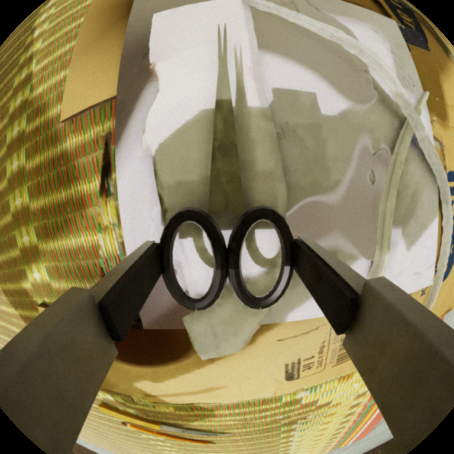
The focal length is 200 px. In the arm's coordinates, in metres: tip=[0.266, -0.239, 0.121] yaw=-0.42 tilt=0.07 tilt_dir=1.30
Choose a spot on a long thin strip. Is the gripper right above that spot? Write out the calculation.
Long thin strip: at (381, 246)
Where the gripper would land: (227, 239)
Gap right in the image ≈ 0.100 m
Gap up in the image ≈ -0.008 m
Image right, in the arm's axes = (cos(yaw), sin(yaw)) = (cos(-0.42), sin(-0.42)) = (0.913, -0.408)
Image up, in the arm's axes = (-sin(yaw), cos(yaw)) = (0.408, 0.913)
Move = gap right * image right + gap up * image up = 0.100 * (0.913, -0.408) + (-0.008) * (0.408, 0.913) = (0.088, -0.048) m
New position = tip + move = (0.266, -0.239) + (0.088, -0.048) = (0.354, -0.287) m
Distance to move = sqrt(0.088^2 + (-0.048)^2) = 0.100 m
Lined up (within 0.02 m)? 0.100 >= 0.02, so no
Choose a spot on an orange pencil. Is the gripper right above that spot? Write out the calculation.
Orange pencil: at (145, 430)
Where the gripper would land: (227, 239)
Gap right in the image ≈ -0.140 m
Gap up in the image ≈ -0.326 m
Image right, in the arm's axes = (cos(yaw), sin(yaw)) = (cos(-0.42), sin(-0.42)) = (0.913, -0.408)
Image up, in the arm's axes = (-sin(yaw), cos(yaw)) = (0.408, 0.913)
Move = gap right * image right + gap up * image up = -0.140 * (0.913, -0.408) + (-0.326) * (0.408, 0.913) = (-0.261, -0.241) m
New position = tip + move = (0.266, -0.239) + (-0.261, -0.241) = (0.005, -0.480) m
Distance to move = sqrt((-0.261)^2 + (-0.241)^2) = 0.355 m
Lined up (within 0.02 m)? 0.355 >= 0.02, so no
